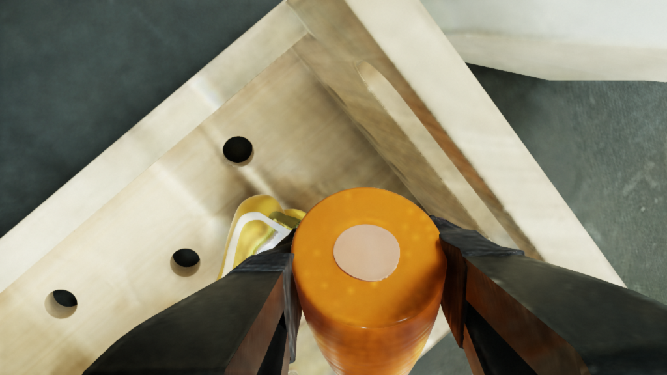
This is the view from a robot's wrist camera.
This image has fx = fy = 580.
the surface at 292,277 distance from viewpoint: 13 cm
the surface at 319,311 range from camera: 12 cm
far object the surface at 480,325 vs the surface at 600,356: The surface at 480,325
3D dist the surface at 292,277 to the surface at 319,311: 1 cm
